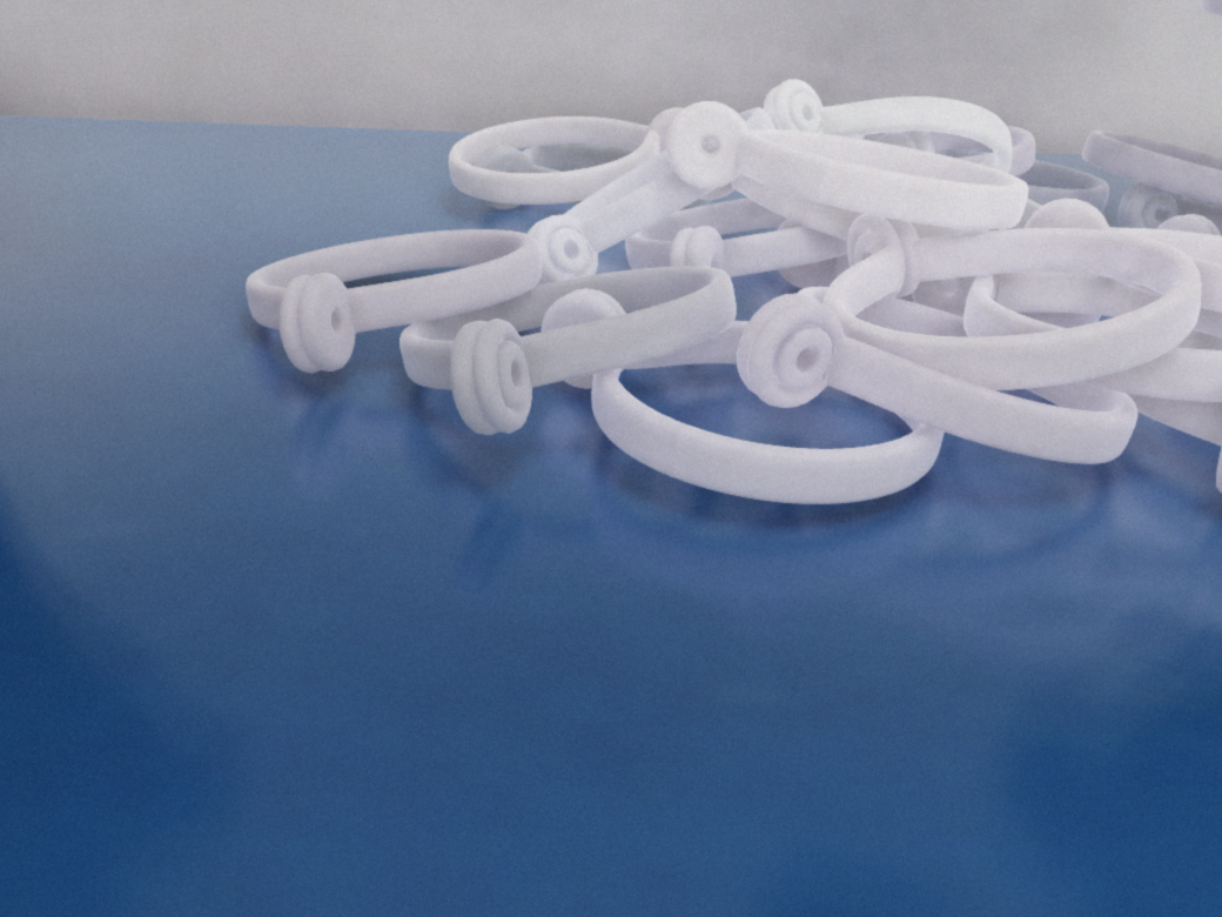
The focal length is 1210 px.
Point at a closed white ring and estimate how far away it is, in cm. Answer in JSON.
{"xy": [874, 179], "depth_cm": 16.3}
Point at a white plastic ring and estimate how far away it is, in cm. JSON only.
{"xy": [501, 374], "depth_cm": 13.2}
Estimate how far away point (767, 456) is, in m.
0.13
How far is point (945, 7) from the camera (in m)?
0.33
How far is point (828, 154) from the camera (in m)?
0.20
